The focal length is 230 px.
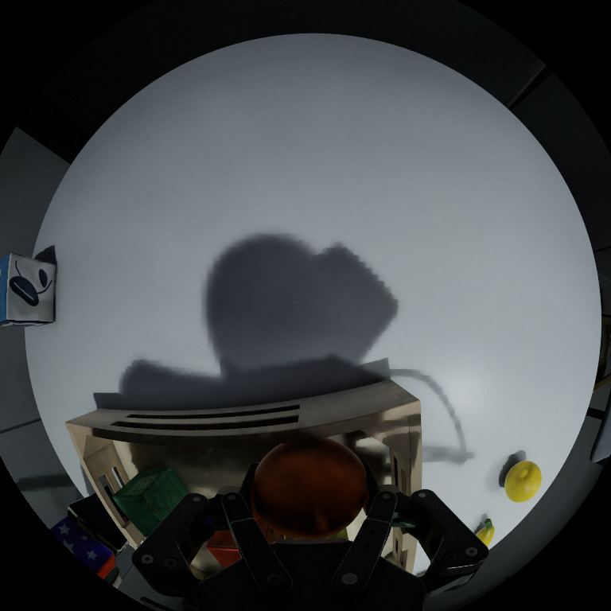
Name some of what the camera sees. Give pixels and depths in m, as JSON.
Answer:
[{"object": "orange fruit", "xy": [299, 484], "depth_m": 0.095}, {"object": "yellow lemon", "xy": [508, 476], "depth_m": 0.148}]

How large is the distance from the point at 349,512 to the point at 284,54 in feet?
1.62

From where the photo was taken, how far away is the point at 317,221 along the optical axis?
0.18 meters

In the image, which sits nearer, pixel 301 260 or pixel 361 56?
pixel 301 260

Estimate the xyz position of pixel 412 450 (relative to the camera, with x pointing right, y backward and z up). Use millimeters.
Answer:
(67, -116, -90)

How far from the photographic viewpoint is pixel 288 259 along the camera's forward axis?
180 mm

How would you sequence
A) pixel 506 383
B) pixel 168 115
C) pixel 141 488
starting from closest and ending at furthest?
pixel 141 488 < pixel 506 383 < pixel 168 115

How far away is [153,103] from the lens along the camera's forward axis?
0.20 metres

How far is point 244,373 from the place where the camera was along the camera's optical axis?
0.574 feet

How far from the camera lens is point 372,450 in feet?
0.54

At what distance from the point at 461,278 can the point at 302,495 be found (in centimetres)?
20.5

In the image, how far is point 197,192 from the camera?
18.5 cm

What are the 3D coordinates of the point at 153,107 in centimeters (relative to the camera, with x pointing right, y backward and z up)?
(-21.5, -19.7, 28.2)

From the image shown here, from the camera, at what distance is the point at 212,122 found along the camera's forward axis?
19.1 centimetres

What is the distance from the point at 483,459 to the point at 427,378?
143 mm

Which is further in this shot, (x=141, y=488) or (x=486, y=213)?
(x=486, y=213)

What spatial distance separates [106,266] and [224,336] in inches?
6.27

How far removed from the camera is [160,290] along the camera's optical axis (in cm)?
17.9
